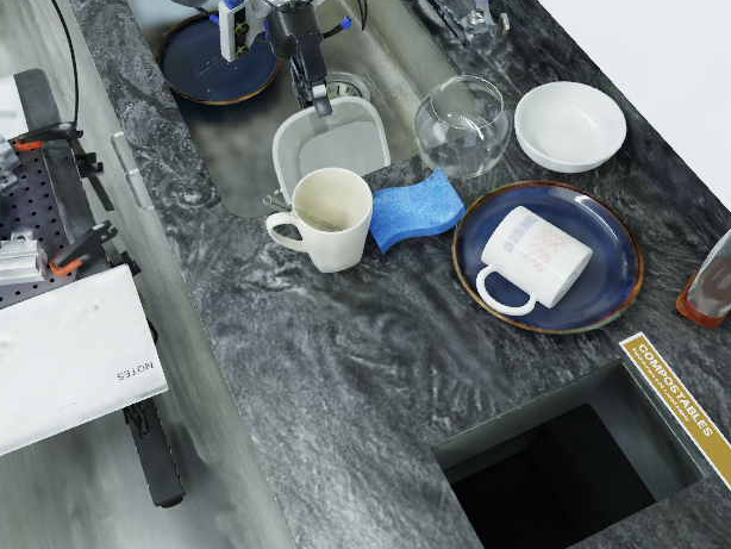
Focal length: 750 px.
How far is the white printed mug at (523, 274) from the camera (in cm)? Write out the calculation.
Real span ≈ 11.4 cm
Opposite edges: (500, 311), (554, 226)
Span in the image = √((554 - 500)² + (311 - 226)²) = 101 px
Distance from the camera = focal length × real span / span in the image = 750 × 11.4 / 101 = 84.7 cm
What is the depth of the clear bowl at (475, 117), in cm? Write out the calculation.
Real span ≈ 13.1 cm
Opposite edges: (462, 76), (462, 178)
Span in the image = 178 - 76 = 102 px
Distance from the camera = focal length × real span / span in the image = 750 × 13.1 / 102 = 96.3 cm
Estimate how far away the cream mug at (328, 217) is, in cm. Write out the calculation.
Real span ≈ 11.7 cm
Opposite edges: (305, 252), (357, 174)
Span in the image = √((357 - 305)² + (252 - 174)²) = 94 px
Distance from the camera = focal length × real span / span in the image = 750 × 11.7 / 94 = 93.4 cm
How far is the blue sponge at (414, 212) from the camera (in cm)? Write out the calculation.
Real span ≈ 6.8 cm
Opposite edges: (404, 187), (424, 235)
Span in the image = √((424 - 404)² + (235 - 187)²) = 52 px
Distance from the camera = focal length × real span / span in the image = 750 × 6.8 / 52 = 98.1 cm
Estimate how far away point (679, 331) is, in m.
0.86
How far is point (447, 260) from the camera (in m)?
0.93
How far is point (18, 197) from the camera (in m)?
1.16
